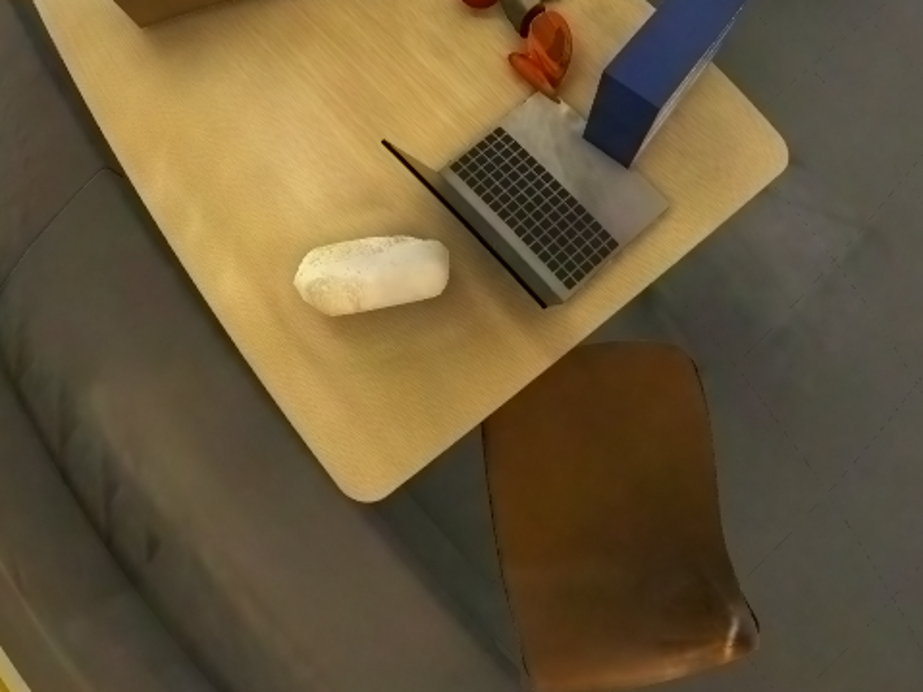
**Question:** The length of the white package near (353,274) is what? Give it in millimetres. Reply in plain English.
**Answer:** around 209mm

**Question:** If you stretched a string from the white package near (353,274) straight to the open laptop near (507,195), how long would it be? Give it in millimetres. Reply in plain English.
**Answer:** I get 256mm.

